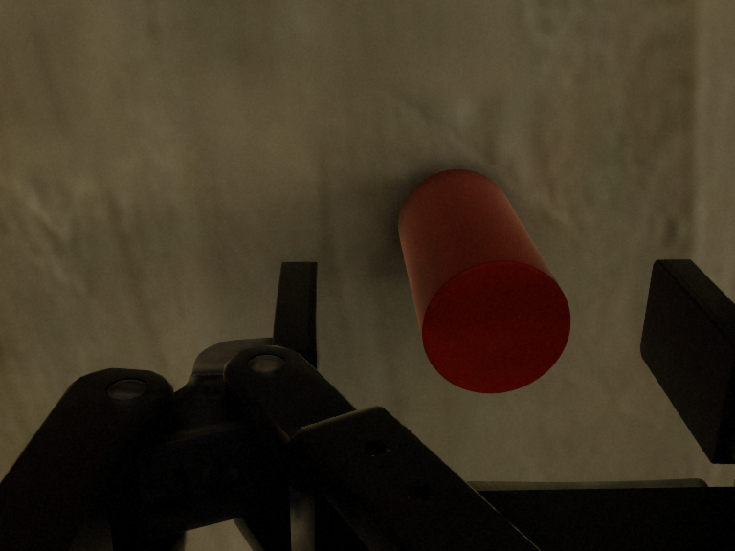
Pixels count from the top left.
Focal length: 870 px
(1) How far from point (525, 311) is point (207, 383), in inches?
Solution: roughly 2.7 in
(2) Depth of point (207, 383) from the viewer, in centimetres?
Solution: Looks like 12.7 cm.
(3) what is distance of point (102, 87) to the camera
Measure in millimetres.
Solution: I'd say 206 mm.
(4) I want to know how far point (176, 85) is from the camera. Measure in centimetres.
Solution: It's roughly 20.7 cm from the lens.
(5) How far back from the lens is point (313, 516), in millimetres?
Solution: Roughly 100 mm.
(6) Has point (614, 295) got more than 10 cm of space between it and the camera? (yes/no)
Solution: yes
